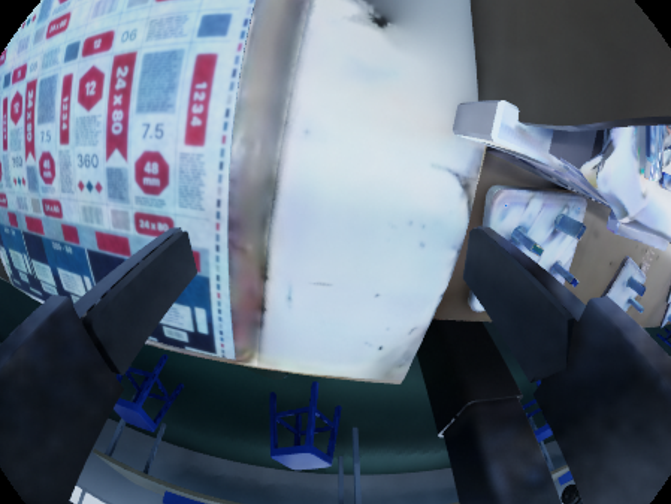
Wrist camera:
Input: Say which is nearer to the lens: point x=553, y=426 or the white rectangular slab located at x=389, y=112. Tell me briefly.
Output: point x=553, y=426
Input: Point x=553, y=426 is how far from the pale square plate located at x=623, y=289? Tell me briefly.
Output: Around 21.6 in.
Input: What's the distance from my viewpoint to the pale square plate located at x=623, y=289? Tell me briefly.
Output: Somewhere near 11.4 in.
